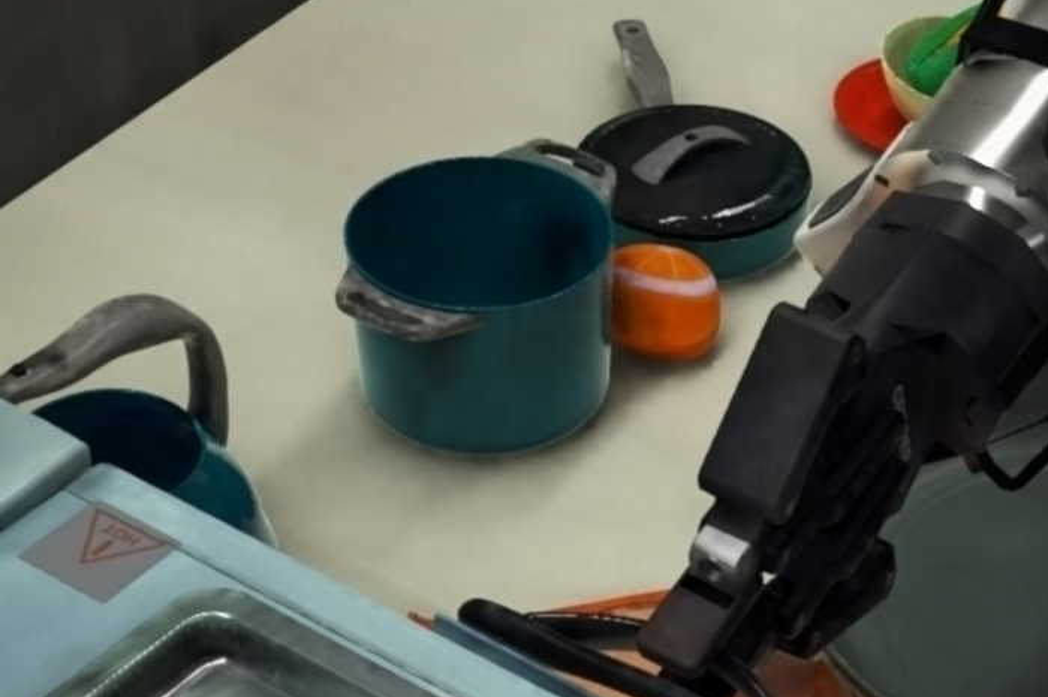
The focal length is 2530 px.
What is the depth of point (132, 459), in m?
1.035
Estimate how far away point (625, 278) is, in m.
1.109
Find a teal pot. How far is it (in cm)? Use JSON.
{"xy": [454, 296], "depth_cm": 114.7}
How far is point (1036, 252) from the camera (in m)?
0.788
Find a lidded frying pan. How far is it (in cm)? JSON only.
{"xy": [668, 172], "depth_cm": 117.9}
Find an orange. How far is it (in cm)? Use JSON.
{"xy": [662, 299], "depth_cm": 110.6}
